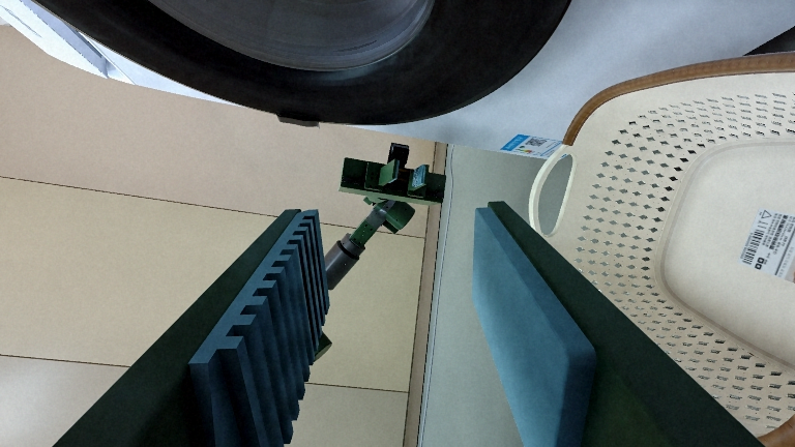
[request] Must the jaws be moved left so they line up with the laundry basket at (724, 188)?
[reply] no
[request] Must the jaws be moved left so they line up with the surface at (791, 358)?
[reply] no
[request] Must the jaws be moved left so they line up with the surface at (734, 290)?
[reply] no
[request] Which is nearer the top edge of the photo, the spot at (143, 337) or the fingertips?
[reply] the fingertips
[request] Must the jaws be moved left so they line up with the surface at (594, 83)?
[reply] no
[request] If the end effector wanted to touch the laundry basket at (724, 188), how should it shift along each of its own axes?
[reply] right: 13.0in, down: 2.6in and forward: 11.2in
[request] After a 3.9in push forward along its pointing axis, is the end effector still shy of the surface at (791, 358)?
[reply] yes
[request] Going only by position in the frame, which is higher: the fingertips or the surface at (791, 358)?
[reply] the fingertips
